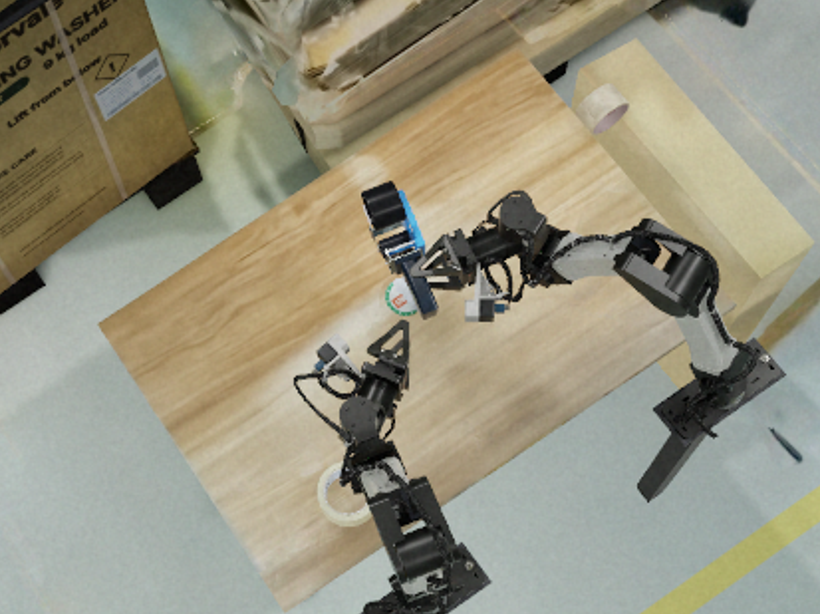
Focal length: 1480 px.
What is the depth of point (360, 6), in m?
2.84
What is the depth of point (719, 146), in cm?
262.2
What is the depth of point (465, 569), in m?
2.40
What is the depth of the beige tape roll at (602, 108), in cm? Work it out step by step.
Physical size ≈ 8.1 cm
Opposite edges: (584, 124), (620, 93)
Size in the image = √((620 − 584)² + (124 − 93)²) = 48 px
Depth = focal length × physical size / size in the image = 1480 × 8.1 / 48 = 249.8 cm
